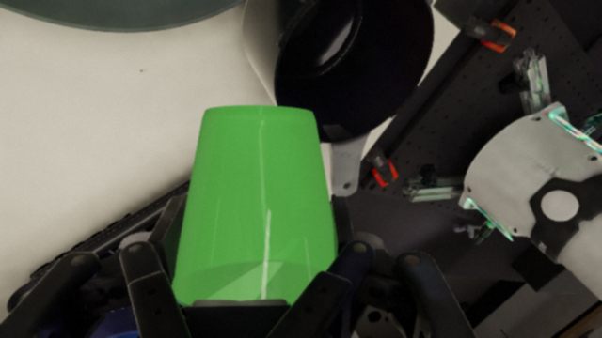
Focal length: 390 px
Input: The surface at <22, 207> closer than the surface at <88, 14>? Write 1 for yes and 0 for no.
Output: 0
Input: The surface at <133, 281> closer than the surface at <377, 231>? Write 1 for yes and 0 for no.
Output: 1
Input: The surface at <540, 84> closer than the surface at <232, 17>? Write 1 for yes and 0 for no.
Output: 0
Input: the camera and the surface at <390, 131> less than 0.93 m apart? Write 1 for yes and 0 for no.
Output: 1
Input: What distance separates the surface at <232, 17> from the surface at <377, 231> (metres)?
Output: 0.459
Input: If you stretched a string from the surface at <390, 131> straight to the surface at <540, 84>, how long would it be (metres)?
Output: 0.205
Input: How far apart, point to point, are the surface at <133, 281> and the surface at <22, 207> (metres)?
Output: 0.237
